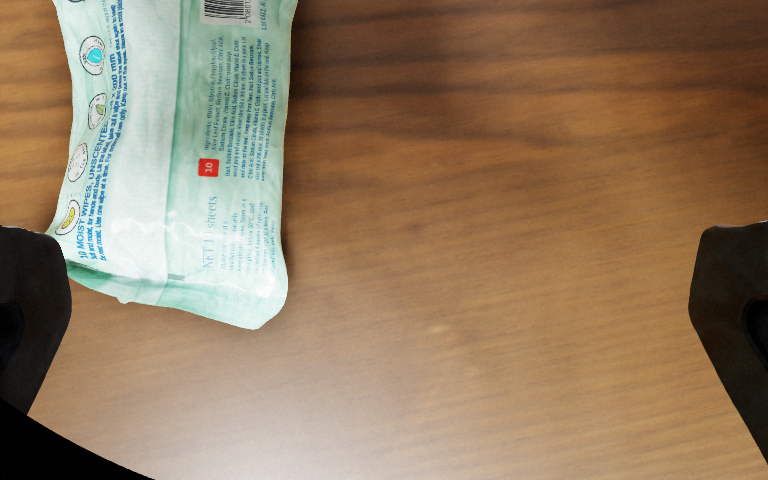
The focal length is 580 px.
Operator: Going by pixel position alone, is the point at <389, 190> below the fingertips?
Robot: no
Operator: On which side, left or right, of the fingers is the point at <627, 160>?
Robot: right
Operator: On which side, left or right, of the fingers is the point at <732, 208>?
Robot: right
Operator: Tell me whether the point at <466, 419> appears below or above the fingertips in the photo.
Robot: below
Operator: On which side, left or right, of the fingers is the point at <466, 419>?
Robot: right
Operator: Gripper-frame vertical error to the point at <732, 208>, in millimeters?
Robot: 21 down
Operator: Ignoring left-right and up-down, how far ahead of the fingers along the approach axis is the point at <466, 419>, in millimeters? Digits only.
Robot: 73
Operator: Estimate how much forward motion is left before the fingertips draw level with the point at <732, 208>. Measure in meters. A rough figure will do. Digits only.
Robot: 0.11
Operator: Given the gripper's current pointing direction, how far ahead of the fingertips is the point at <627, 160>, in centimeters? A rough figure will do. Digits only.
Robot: 12
